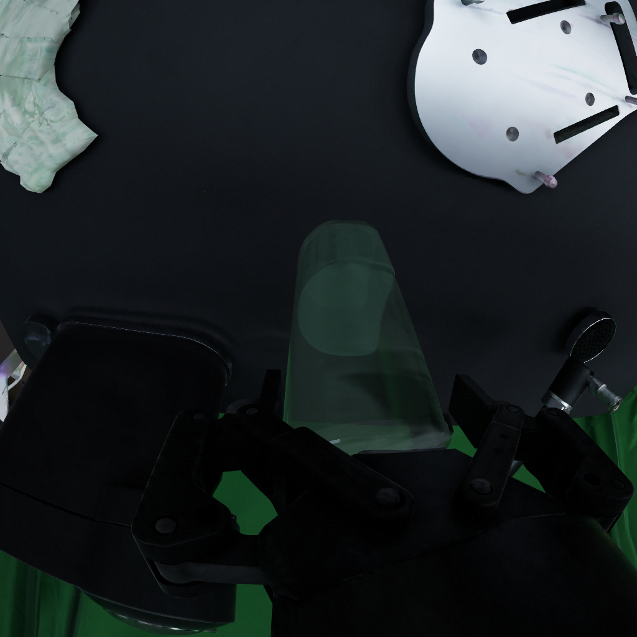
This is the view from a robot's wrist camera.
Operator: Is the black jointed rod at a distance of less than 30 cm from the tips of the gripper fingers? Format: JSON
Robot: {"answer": true}
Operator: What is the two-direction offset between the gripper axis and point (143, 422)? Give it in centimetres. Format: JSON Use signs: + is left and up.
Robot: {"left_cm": 18.5, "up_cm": -8.7}
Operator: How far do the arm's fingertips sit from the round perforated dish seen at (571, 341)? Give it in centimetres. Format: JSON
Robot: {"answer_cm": 37.2}
